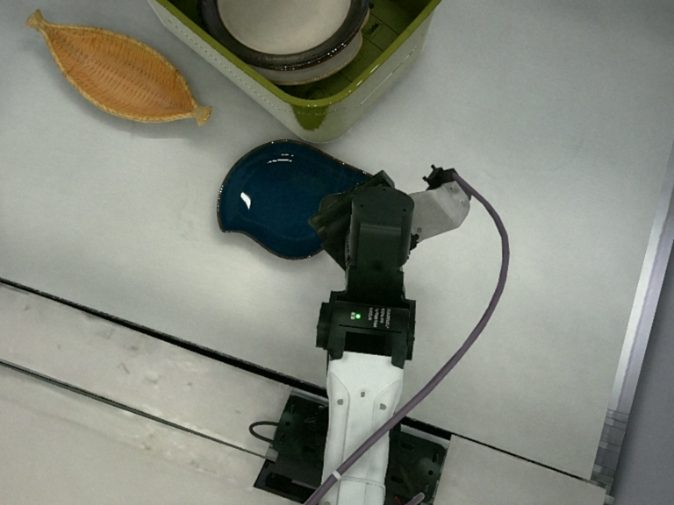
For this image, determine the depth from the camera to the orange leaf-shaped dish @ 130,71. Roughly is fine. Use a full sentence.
The photo places the orange leaf-shaped dish @ 130,71 at a depth of 1.06 metres.
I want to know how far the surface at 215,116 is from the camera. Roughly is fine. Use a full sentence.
The depth of the surface at 215,116 is 1.04 metres.
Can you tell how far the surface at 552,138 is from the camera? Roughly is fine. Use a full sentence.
The scene depth at the surface at 552,138 is 1.02 metres.
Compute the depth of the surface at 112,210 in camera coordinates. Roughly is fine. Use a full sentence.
Seen from the camera, the surface at 112,210 lies at a depth of 1.01 metres.
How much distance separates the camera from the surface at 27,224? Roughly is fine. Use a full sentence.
The camera is separated from the surface at 27,224 by 1.01 metres.
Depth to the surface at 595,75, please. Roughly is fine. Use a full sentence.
From the lens, the surface at 595,75 is about 1.04 metres away.
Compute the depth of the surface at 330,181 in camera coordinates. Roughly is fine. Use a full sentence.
The surface at 330,181 is at a depth of 1.00 metres.
